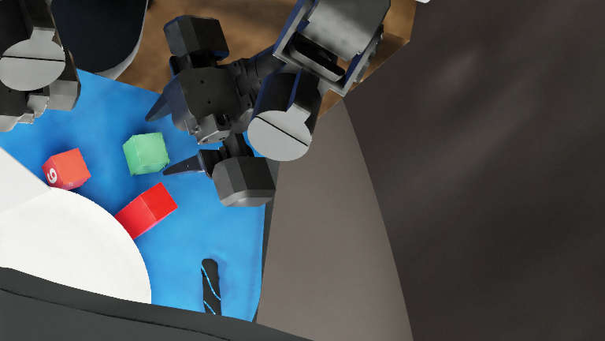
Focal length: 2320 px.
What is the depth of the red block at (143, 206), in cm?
211.5
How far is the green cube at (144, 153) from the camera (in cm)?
220.7
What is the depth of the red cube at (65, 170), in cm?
220.7
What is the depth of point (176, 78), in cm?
210.4
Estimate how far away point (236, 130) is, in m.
2.160
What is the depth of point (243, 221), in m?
2.273
